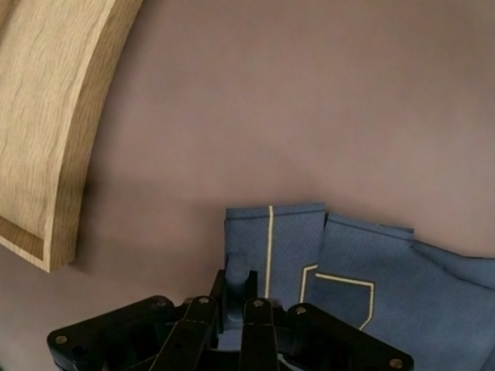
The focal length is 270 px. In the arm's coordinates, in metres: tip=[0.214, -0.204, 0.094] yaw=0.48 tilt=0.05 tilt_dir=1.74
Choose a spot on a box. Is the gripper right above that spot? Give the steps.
Box: pixel (23, 36)
Going straight down, the gripper lands at: (242, 256)
Gap right in the image: about -0.252 m
Gap up in the image: about 0.226 m
Image right, in the arm's axes = (cos(yaw), sin(yaw)) = (cos(0.48), sin(0.48)) = (0.887, 0.462)
Image up, in the arm's axes = (-sin(yaw), cos(yaw)) = (-0.462, 0.887)
Move = gap right * image right + gap up * image up = -0.252 * (0.887, 0.462) + 0.226 * (-0.462, 0.887) = (-0.328, 0.084) m
Target = tip + move = (0.214, -0.204) + (-0.328, 0.084) = (-0.114, -0.120) m
Length of the move = sqrt((-0.328)^2 + 0.084^2) = 0.339 m
Lined up (within 0.02 m)? 0.339 >= 0.02, so no
